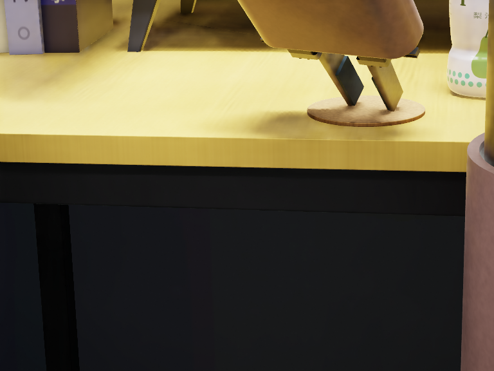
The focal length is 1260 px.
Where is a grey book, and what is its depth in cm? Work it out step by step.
Position in the image: (22, 11)
Endpoints: (6, 28), (42, 25)
Size in the image = sqrt((42 - 6)^2 + (28 - 25)^2) = 36 px
True size ≈ 3.8 cm
Distance from the camera = focal length * true size / size in the image = 1260 * 3.8 / 36 = 133.0 cm
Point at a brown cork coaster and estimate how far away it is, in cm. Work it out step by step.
Position in the image: (339, 115)
Endpoints: (306, 111), (425, 111)
Size in the image = 425 - 306 = 119 px
True size ≈ 10.0 cm
Distance from the camera = focal length * true size / size in the image = 1260 * 10.0 / 119 = 105.9 cm
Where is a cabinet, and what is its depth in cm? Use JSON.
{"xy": [144, 9], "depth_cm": 136.4}
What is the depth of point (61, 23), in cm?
136.4
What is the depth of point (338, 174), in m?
1.018
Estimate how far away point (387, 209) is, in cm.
102.0
